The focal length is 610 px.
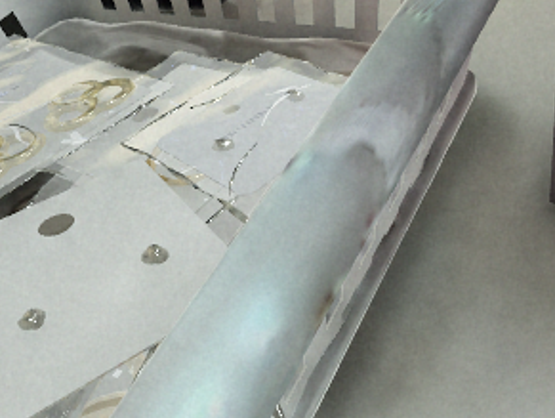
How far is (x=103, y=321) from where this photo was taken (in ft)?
0.33

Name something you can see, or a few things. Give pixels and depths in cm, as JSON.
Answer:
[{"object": "white basket", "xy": [199, 415], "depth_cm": 4.6}]

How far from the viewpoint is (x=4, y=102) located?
0.17m

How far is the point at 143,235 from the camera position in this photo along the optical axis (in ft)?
0.38

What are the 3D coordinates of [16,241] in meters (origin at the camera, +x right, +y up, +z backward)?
(-0.049, -0.006, -0.120)

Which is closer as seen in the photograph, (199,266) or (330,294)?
(330,294)

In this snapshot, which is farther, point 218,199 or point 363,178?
point 218,199

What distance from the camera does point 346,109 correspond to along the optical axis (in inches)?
2.60

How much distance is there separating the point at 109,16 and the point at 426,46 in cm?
17.3

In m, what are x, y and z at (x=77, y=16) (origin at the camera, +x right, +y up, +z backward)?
(-0.072, 0.070, -0.225)

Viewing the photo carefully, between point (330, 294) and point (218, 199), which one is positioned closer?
point (330, 294)

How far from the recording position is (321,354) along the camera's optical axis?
0.11 metres

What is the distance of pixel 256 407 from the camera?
0.05 metres

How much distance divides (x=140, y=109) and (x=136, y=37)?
5.5 cm

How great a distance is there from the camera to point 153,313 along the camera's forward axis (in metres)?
0.10

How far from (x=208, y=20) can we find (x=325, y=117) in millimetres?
140

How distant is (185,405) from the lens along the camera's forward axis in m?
0.05

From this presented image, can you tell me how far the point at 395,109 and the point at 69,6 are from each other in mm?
191
